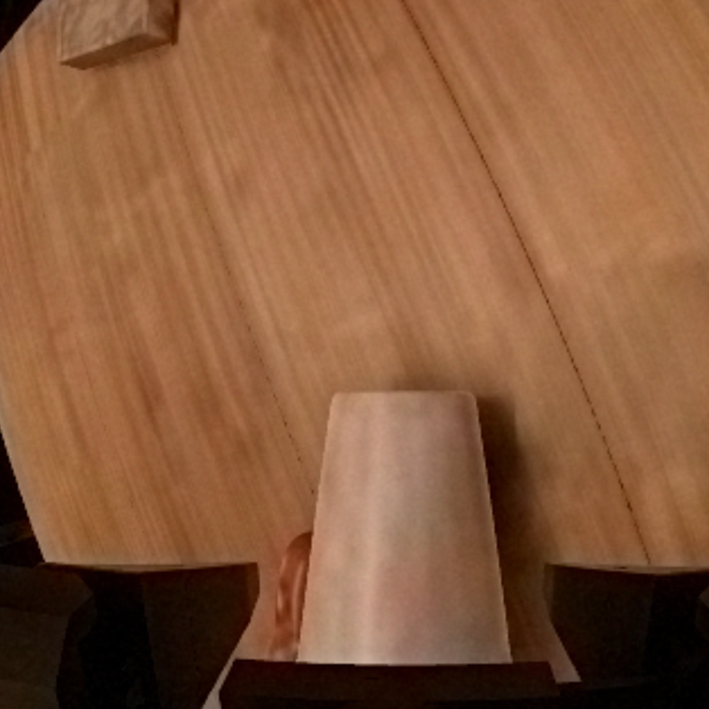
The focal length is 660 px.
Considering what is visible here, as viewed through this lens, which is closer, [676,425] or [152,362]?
[676,425]

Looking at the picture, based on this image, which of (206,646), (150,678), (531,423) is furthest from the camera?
(531,423)

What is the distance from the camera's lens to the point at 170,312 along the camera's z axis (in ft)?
1.28

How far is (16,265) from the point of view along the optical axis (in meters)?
0.48

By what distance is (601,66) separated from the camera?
253 mm

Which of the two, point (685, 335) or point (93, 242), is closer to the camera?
point (685, 335)

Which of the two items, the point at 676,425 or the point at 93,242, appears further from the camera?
the point at 93,242

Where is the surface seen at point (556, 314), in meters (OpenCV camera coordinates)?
(0.086, -0.017, 0.274)

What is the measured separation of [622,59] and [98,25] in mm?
325

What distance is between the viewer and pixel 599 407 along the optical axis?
0.27 metres

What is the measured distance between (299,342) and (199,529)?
142mm

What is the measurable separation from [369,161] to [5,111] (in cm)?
36.5

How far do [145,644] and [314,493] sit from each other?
8.85 inches

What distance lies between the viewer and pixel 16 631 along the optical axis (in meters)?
0.10

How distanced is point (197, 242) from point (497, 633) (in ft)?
0.87

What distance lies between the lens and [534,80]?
0.27m

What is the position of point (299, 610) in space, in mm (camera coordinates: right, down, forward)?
(-29, 128, 315)

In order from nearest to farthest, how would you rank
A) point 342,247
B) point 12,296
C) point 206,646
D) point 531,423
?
1. point 206,646
2. point 531,423
3. point 342,247
4. point 12,296

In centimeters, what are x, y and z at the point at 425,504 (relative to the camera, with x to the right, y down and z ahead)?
(2.6, 5.6, 24.1)

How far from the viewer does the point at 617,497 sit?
10.45 inches

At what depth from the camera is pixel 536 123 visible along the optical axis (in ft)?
0.89

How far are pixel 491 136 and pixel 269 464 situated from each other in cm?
20.6

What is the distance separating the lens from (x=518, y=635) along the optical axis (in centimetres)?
29.3
